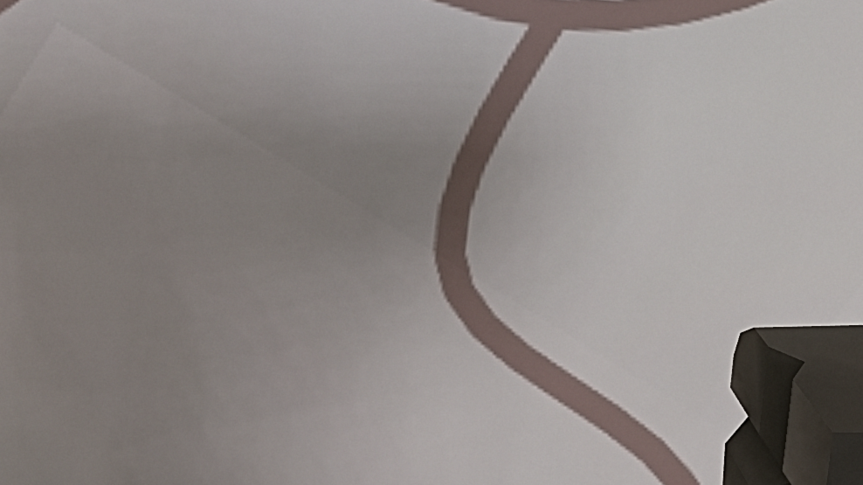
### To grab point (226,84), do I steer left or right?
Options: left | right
left

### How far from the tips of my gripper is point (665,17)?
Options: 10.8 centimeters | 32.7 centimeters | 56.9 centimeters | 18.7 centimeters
32.7 centimeters

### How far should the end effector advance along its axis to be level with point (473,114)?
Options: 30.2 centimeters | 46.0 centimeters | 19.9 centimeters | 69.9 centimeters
30.2 centimeters

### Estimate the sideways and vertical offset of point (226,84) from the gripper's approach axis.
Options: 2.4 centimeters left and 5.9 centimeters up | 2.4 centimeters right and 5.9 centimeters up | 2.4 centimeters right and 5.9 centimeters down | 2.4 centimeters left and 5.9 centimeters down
2.4 centimeters left and 5.9 centimeters down

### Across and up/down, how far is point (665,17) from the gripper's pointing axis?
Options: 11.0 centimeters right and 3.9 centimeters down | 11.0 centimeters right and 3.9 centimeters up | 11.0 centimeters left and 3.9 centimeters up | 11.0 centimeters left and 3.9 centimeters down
11.0 centimeters right and 3.9 centimeters down

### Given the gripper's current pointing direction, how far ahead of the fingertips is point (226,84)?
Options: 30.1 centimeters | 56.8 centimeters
30.1 centimeters

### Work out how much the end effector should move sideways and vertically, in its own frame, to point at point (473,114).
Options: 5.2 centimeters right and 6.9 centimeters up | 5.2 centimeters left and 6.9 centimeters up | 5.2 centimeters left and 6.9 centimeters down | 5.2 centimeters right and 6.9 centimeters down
5.2 centimeters right and 6.9 centimeters down

